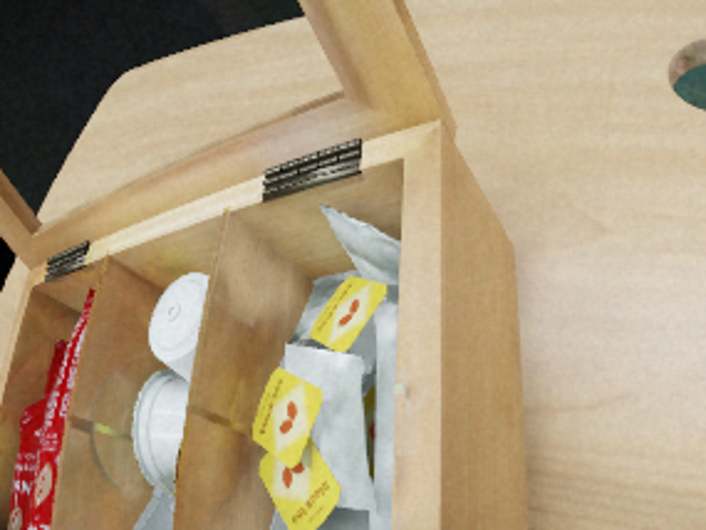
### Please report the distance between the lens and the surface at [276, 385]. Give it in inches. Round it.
7

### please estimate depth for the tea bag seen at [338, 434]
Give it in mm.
156

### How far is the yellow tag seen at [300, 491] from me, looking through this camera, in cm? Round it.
16

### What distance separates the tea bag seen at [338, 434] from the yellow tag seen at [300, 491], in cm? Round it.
2

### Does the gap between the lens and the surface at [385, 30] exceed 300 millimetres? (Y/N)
N

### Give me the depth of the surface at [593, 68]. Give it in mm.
241

